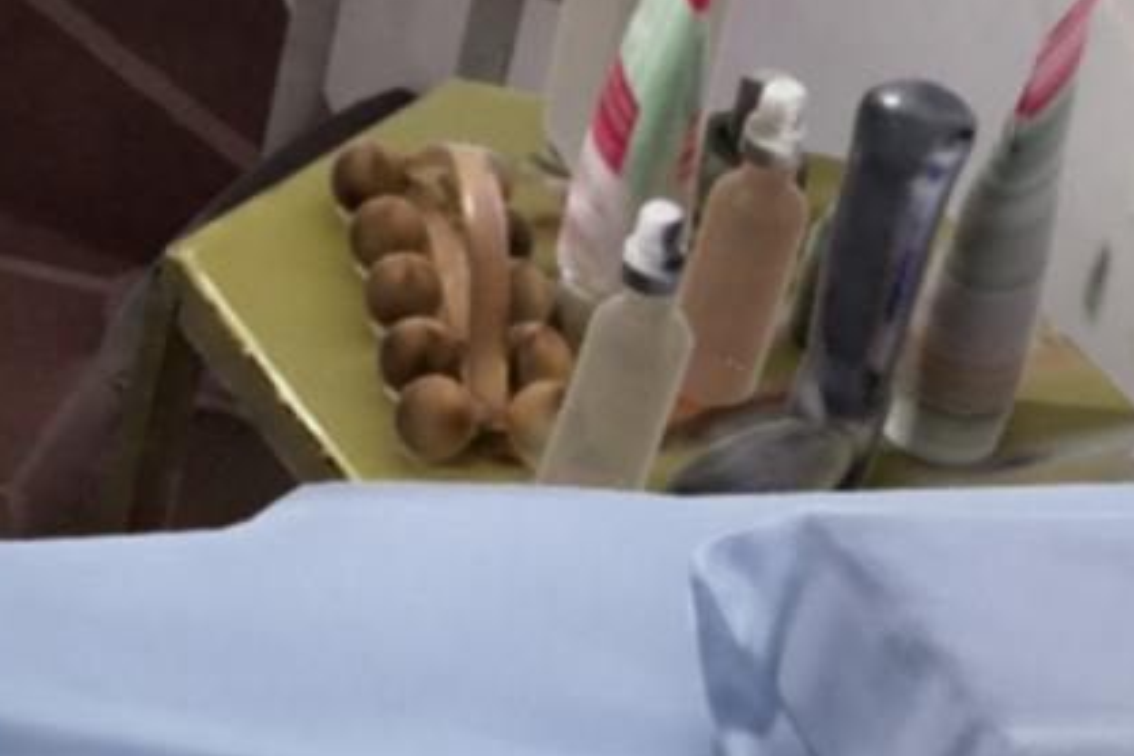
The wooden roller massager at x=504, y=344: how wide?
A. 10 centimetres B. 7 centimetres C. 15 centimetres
B
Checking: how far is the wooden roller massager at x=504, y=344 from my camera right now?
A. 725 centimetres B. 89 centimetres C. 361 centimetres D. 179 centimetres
D
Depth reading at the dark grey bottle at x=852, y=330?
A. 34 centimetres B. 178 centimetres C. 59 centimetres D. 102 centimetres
B
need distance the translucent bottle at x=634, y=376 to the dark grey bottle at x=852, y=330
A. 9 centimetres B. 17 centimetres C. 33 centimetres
A
